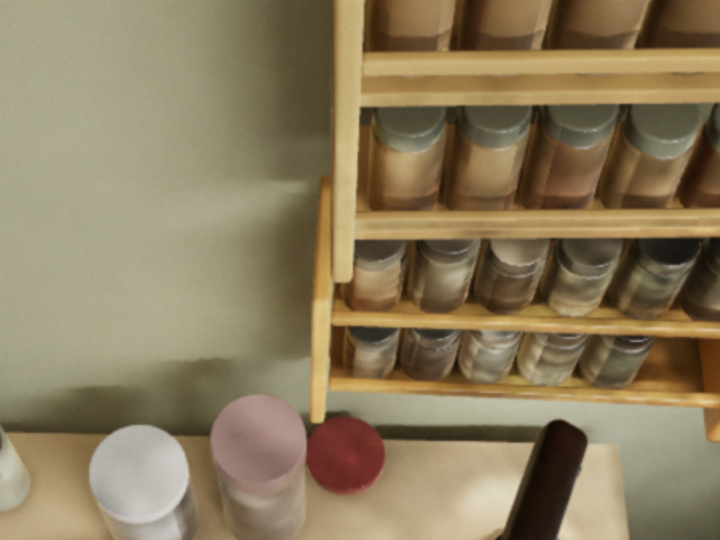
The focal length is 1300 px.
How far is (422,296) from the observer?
91.8 centimetres

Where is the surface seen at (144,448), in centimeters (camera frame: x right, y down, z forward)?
(-18.2, 15.1, 108.6)

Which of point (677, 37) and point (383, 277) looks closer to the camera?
point (677, 37)

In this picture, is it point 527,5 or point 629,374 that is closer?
point 527,5

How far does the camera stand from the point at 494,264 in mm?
884

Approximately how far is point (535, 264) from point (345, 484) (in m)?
0.406

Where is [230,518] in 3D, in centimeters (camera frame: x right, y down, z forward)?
(-11.4, 22.0, 114.2)

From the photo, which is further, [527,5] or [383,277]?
[383,277]

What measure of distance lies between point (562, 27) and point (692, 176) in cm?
16.7

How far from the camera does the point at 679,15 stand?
0.639 m

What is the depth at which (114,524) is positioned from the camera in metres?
1.093

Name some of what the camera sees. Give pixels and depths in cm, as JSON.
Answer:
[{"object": "jar", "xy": [146, 500], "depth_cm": 106.4}, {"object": "red lid", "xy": [352, 457], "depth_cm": 121.7}]

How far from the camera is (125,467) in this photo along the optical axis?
107.7 centimetres

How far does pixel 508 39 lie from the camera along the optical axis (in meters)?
0.642

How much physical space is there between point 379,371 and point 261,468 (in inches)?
4.78

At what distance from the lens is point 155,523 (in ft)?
3.532

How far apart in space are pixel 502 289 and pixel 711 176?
18.7 centimetres

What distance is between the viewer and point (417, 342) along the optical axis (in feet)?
3.274
